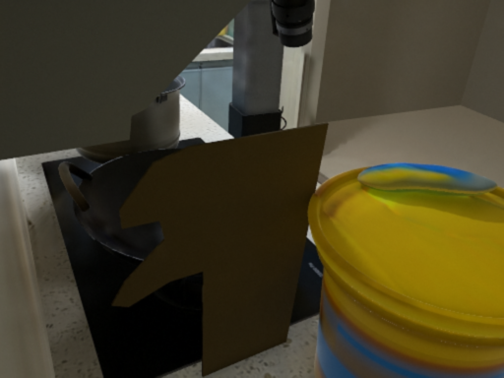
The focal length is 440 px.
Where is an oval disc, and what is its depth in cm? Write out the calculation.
Location: (399, 175)
Edge pixels: (359, 175), (496, 184)
Size in the image = √((496 - 359)² + (184 - 175)²) = 137 px
Physical size ≈ 16.1 cm
Distance from the camera = focal length · physical size / size in the image = 440 · 16.1 / 137 = 51.7 cm
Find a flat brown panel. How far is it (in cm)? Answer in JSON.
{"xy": [260, 200], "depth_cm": 49.0}
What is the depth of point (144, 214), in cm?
42.4
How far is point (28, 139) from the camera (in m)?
0.314
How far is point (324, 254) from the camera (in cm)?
43.8
